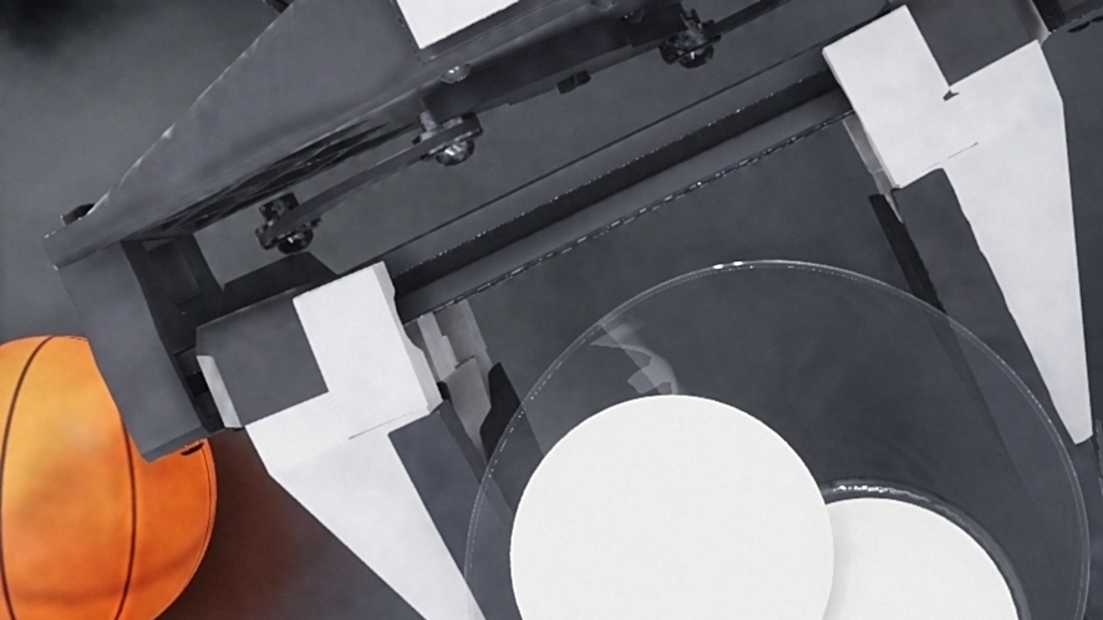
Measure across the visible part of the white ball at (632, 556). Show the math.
Physical span ≈ 3.8 cm
Edge pixels: (511, 556), (832, 556)
Apparent span = 832 - 511 = 321 px
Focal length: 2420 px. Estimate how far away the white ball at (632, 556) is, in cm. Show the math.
Depth = focal length * physical span / apparent span = 2420 * 3.8 / 321 = 28.6 cm
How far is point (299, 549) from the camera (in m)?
0.510
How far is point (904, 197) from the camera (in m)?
0.317
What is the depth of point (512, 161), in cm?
52.1
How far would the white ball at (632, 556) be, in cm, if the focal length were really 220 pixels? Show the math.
Depth = focal length * physical span / apparent span = 220 * 3.8 / 321 = 2.6 cm
